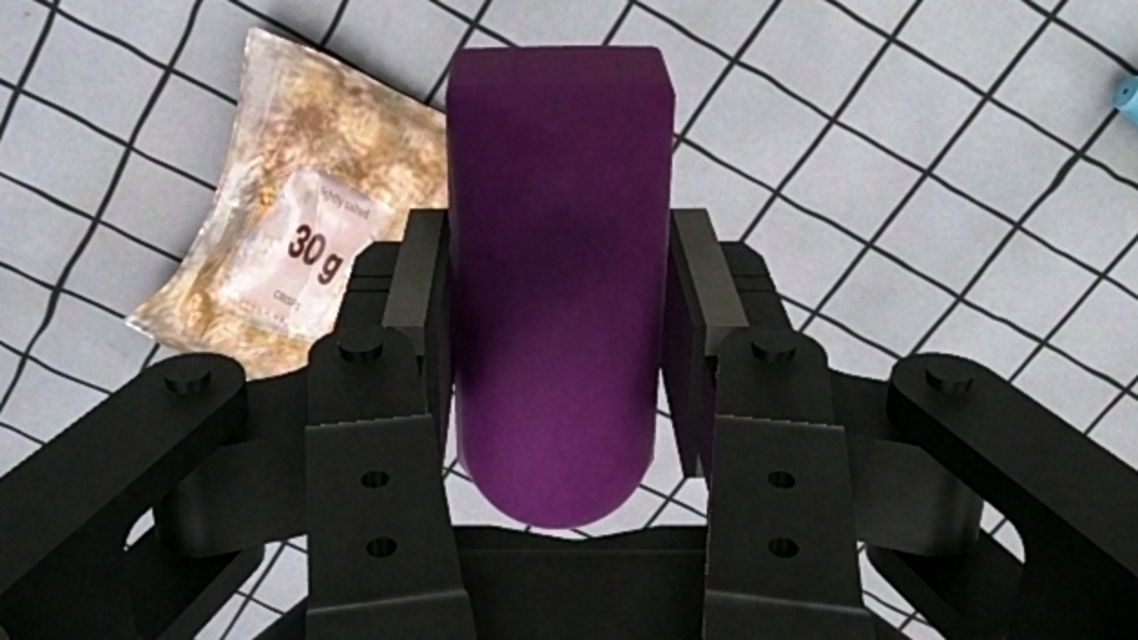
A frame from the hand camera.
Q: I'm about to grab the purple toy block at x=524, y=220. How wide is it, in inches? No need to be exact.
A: About 1 in
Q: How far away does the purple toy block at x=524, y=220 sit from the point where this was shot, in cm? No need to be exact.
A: About 15 cm
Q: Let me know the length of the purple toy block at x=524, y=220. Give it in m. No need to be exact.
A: About 0.07 m
